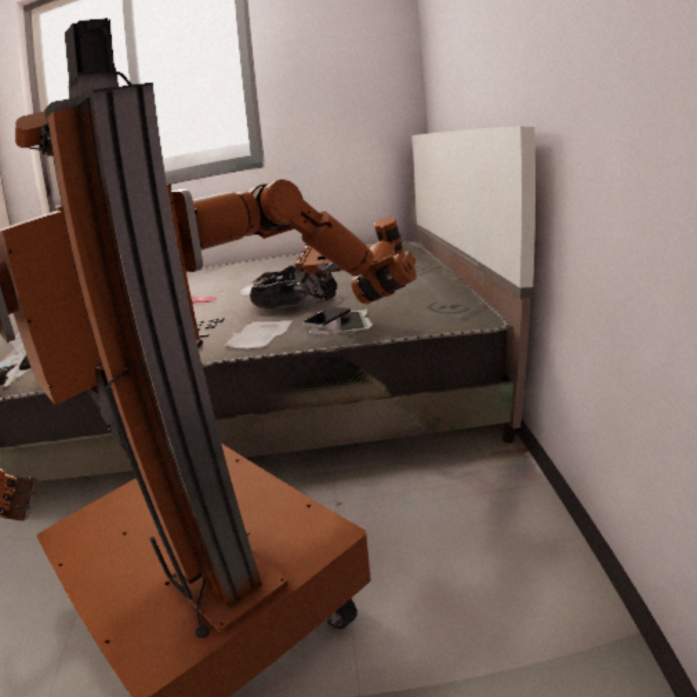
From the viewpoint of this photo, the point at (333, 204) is 2.81 meters away.
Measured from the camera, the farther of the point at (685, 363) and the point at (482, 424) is the point at (482, 424).
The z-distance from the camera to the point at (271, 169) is 2.70 meters.
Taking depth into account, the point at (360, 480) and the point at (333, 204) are 1.73 meters apart.
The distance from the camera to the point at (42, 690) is 0.90 meters.
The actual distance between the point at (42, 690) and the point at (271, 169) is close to 2.62 meters.
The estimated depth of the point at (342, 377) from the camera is 1.58 meters.
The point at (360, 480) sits 1.65 meters from the camera.
